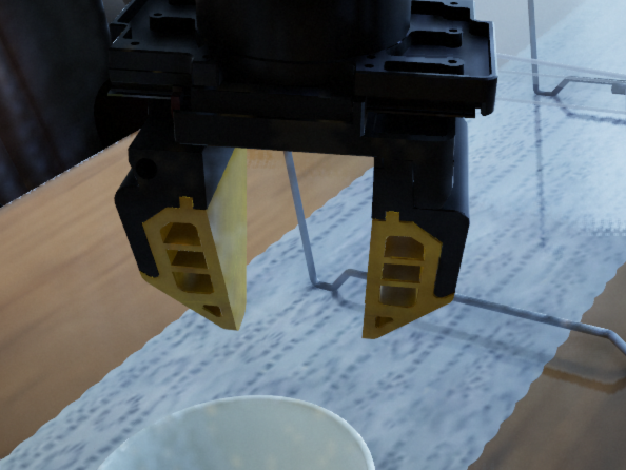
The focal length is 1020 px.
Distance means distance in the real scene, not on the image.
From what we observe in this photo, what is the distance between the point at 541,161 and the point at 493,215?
7.5 centimetres

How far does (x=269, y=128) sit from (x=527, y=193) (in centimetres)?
40.6

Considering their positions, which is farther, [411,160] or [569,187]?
[569,187]

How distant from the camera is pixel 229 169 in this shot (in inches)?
11.78

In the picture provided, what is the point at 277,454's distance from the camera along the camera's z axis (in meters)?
0.40

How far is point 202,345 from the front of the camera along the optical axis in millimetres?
543

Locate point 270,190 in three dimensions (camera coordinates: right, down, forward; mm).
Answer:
(-29, -30, 693)

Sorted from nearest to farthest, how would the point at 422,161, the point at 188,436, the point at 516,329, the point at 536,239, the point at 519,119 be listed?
the point at 422,161, the point at 188,436, the point at 516,329, the point at 536,239, the point at 519,119

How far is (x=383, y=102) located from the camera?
0.25 m

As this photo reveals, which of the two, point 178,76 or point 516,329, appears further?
point 516,329

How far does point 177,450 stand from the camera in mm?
394

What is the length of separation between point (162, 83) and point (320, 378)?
0.883 feet

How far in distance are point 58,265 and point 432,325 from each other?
0.836 feet

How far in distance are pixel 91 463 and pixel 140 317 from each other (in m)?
0.12

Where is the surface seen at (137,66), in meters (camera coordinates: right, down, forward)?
(-0.044, -0.042, 0.257)

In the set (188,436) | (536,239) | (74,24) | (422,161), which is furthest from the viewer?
(74,24)

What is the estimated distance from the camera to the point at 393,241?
28.7cm

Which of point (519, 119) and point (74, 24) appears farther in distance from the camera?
point (74, 24)

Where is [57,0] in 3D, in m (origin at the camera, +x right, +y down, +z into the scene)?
(-0.397, -0.364, 1.583)

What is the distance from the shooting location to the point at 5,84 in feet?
5.10

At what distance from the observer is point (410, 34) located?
268mm

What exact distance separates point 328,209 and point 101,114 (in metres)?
1.04

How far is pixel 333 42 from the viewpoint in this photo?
0.25 meters
